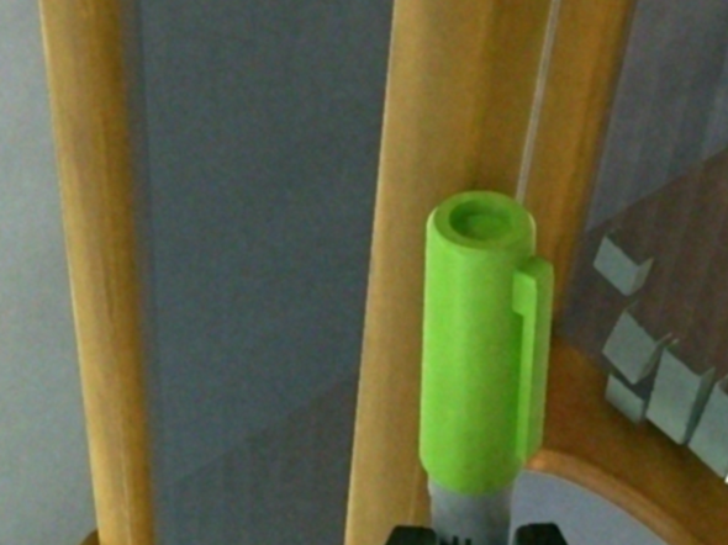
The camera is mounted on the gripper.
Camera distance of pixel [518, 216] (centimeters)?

16.6 centimeters

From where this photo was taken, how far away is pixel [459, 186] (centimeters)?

18.4 centimeters

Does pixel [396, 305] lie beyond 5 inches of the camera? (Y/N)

Y

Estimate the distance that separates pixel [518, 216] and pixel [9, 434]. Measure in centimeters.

29.9 centimeters

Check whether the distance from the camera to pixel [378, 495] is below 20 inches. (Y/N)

Y

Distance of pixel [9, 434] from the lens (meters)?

0.437 meters

